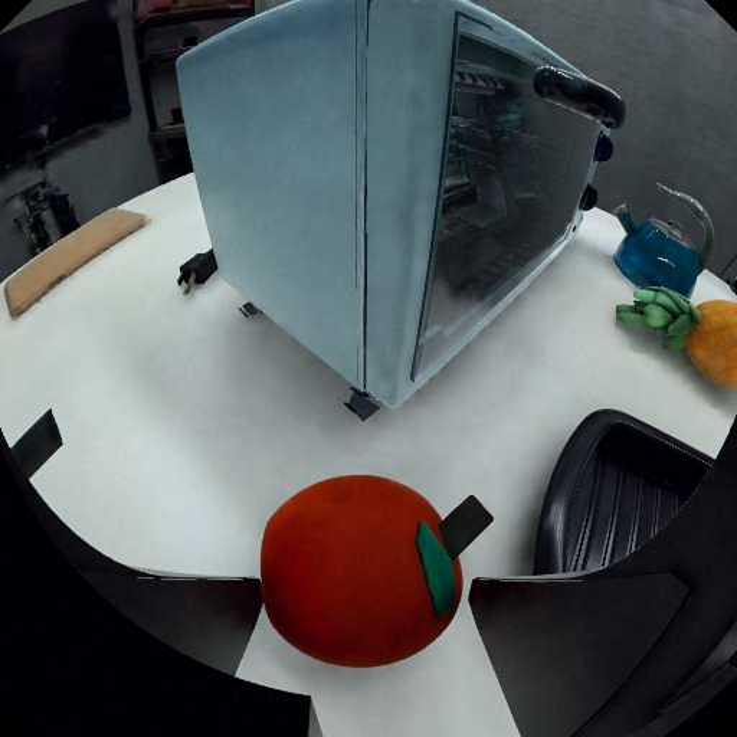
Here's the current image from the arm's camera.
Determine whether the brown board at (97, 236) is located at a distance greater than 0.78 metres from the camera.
No
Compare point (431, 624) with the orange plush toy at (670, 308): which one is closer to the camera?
point (431, 624)
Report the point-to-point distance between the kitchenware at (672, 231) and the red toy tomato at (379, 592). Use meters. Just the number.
0.457
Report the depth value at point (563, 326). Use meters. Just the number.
0.266
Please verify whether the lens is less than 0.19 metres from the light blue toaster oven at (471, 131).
Yes
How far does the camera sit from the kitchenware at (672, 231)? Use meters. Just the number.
0.267
